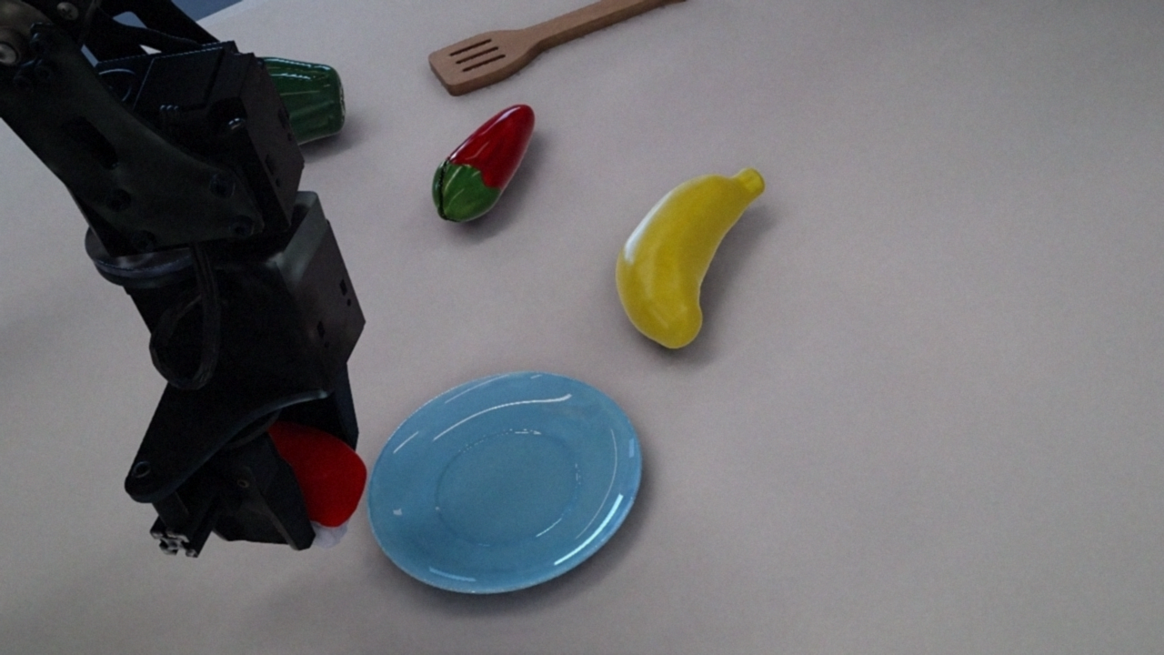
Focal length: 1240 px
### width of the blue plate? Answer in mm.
I'd say 94 mm.

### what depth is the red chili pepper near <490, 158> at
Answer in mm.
Around 523 mm.

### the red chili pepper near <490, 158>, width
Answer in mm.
My estimate is 26 mm.

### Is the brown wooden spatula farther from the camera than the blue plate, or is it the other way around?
the brown wooden spatula

